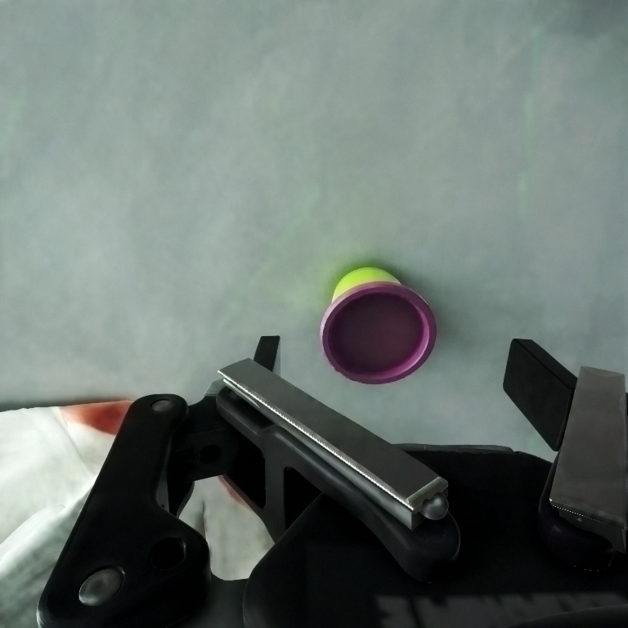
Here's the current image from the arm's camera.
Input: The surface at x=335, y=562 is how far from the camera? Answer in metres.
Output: About 0.069 m
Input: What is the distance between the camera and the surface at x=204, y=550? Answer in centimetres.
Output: About 6.8 cm
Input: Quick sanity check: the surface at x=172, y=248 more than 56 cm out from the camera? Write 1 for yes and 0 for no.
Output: 0
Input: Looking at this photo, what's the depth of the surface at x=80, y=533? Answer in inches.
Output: About 2.7 in
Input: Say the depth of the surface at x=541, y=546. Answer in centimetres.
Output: About 7.4 cm
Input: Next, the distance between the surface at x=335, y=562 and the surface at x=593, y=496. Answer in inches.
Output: About 1.7 in
